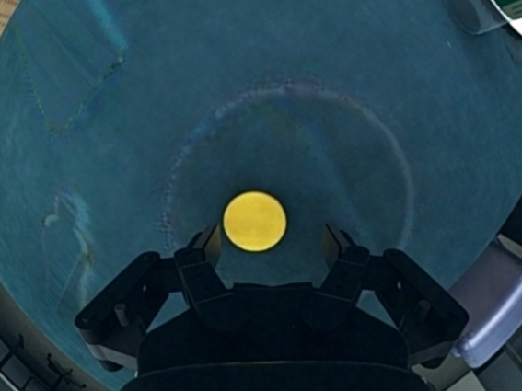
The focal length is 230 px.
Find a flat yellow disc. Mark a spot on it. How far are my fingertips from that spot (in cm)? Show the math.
Where the fingertips would meet: at (271, 237), depth: about 15.3 cm
Flat yellow disc: at (245, 218), depth: about 17.7 cm
Forward = object depth - fingertip depth = 17.7 - 15.3 = 2.4 cm
Right of the fingertips: about -1.9 cm
Down from the fingertips: about -1.1 cm
Distance = sqrt(forward^2 + right^2 + down^2) = sqrt(2.4^2 + (-1.9)^2 + (-1.1)^2) = 3.3 cm
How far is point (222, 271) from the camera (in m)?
0.199
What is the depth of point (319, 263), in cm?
19.4
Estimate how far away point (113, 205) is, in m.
0.185
